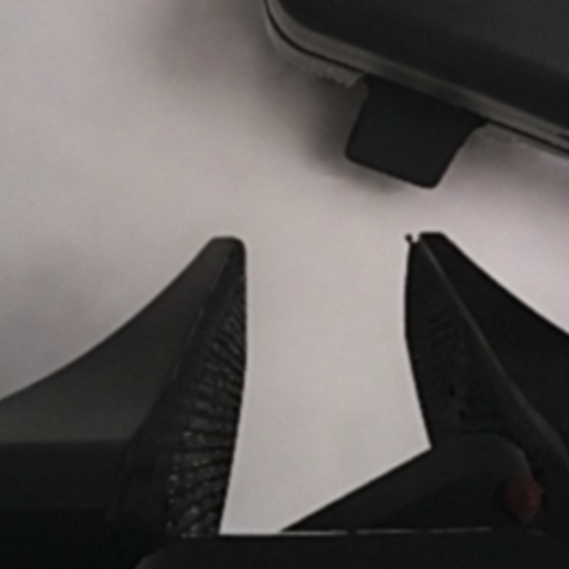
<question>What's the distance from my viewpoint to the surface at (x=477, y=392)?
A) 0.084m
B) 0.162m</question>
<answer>A</answer>
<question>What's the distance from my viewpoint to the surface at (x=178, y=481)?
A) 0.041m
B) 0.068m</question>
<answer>B</answer>
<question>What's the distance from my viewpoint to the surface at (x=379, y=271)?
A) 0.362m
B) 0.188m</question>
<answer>B</answer>
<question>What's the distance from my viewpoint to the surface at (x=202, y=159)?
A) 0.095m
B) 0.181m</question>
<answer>B</answer>
